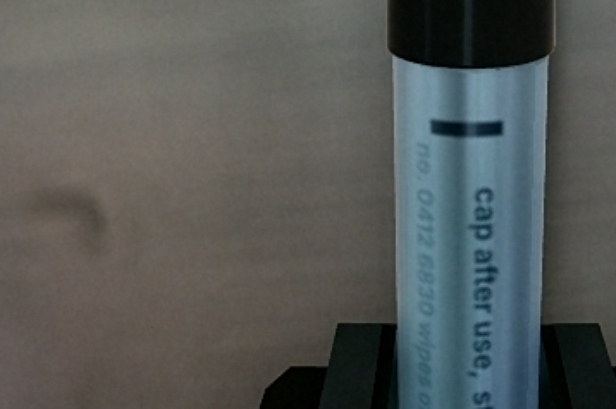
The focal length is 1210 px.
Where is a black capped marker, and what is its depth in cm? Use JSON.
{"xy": [474, 115], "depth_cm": 11.4}
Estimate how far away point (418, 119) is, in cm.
11.6
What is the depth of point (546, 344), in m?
0.128
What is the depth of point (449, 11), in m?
0.110
